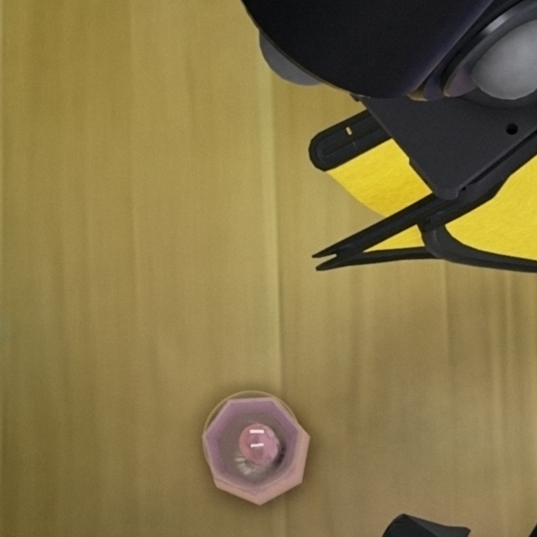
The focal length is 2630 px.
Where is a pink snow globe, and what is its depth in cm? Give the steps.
Pixel: (270, 436)
Edges: (211, 469), (297, 422)
Apparent size = √((297 − 211)² + (469 − 422)²) = 98 px
Physical size ≈ 4.3 cm
Depth = focal length × physical size ÷ apparent size = 2630 × 4.3 ÷ 98 = 115.4 cm
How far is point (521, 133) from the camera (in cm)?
85.0
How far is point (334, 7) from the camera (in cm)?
67.9
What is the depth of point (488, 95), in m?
0.839
